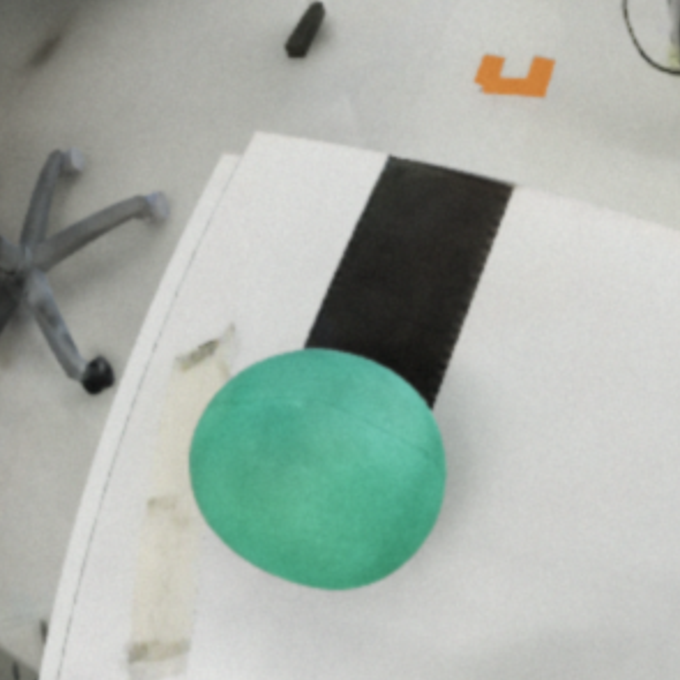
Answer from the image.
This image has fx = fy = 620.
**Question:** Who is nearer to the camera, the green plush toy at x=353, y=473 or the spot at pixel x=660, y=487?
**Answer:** green plush toy at x=353, y=473

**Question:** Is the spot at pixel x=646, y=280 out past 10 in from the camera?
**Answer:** No.

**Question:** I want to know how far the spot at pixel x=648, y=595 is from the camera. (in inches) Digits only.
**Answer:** 6.3

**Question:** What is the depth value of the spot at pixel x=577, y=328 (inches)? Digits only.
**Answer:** 7.6

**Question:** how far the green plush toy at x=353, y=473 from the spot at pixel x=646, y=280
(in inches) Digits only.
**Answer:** 4.9

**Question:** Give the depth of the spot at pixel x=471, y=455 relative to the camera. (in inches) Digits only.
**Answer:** 7.4

